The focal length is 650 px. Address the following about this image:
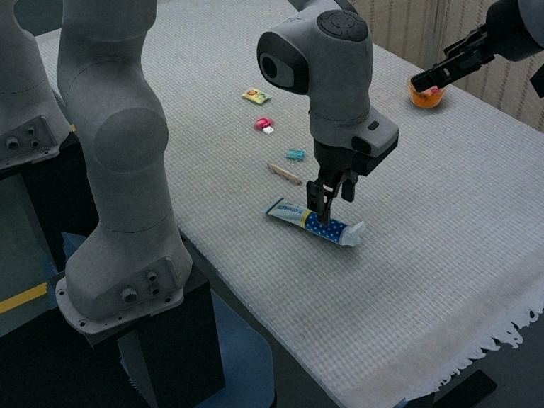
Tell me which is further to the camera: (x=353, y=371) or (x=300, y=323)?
(x=300, y=323)

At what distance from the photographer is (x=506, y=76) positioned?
79.58 inches

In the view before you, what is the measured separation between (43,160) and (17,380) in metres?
0.59

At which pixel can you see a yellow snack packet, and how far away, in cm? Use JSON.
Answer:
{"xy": [260, 96], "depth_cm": 146.8}

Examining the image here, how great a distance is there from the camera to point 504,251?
3.583 ft

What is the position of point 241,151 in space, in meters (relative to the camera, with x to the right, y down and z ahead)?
(-0.062, -0.107, 1.331)

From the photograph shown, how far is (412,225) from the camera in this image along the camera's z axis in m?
1.15

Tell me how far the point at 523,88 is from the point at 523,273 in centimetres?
111.1

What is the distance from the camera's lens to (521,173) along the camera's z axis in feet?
4.08

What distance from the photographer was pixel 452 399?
167.5cm

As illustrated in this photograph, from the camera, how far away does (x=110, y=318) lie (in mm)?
999

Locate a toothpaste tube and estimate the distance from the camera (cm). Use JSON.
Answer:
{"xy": [339, 235], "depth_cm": 109.1}

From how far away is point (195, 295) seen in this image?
1.08 metres

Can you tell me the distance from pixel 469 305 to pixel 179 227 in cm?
51.4

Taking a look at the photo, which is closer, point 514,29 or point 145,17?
point 514,29

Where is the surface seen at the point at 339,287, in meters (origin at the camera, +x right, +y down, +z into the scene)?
(0.109, 0.135, 1.047)

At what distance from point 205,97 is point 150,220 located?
609 mm

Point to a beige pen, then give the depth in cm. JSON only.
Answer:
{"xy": [287, 173], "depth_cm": 125.5}

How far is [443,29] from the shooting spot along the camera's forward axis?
2.12 metres

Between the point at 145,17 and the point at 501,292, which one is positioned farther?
the point at 501,292
